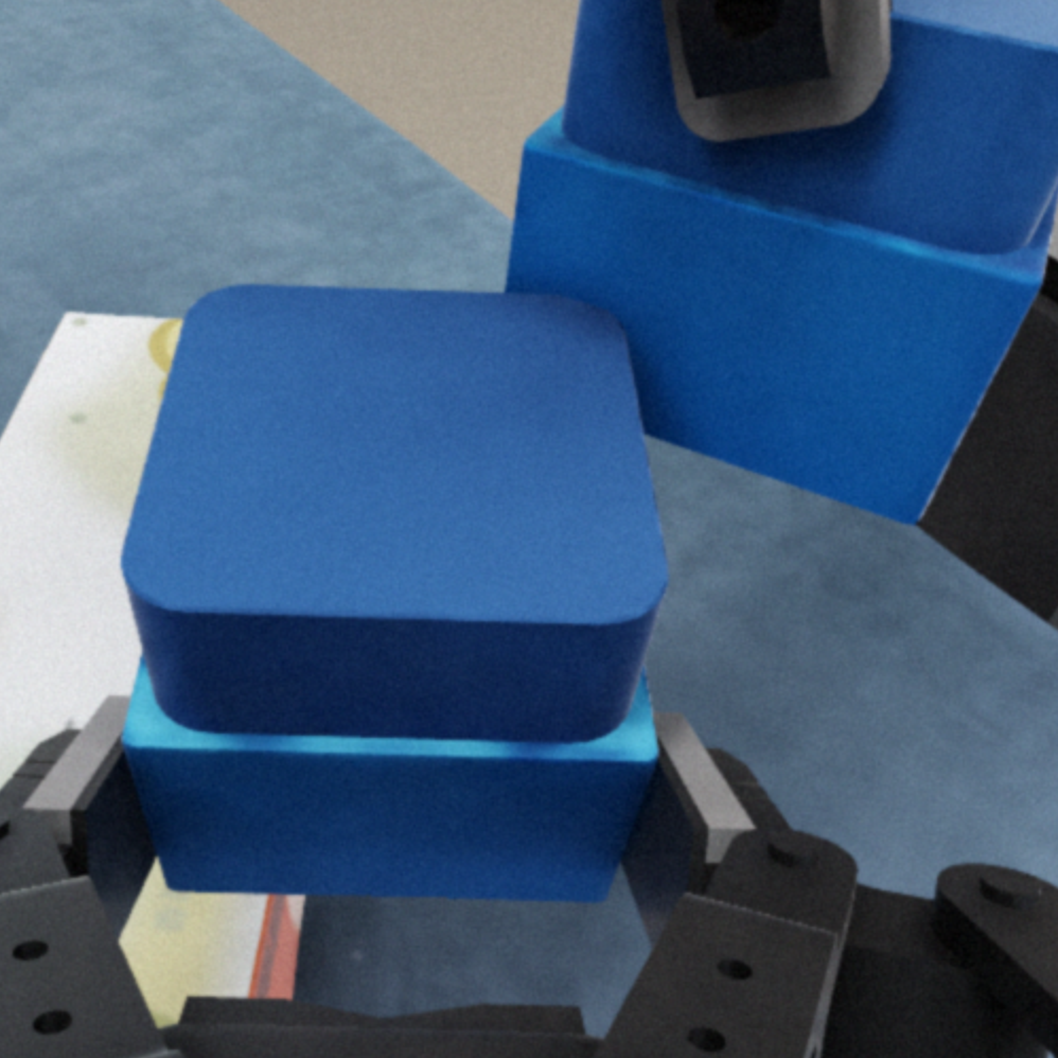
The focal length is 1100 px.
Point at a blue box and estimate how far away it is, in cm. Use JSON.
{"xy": [310, 480], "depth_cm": 12.5}
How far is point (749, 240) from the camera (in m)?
0.134
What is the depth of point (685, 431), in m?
0.156
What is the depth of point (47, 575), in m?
0.246
